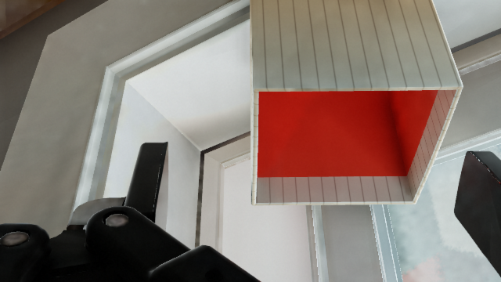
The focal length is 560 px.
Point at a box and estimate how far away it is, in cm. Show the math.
Pixel: (365, 70)
Endpoints: (250, 103), (457, 101)
Size in pixels = sqrt((457 - 250)**2 + (103 - 101)**2) = 207 px
Actual size ~ 7.2 cm
Distance = focal length * actual size / size in pixels = 560 * 7.2 / 207 = 19.5 cm
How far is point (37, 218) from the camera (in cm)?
25.3
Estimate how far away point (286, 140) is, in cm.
26.4
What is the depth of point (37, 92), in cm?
32.1
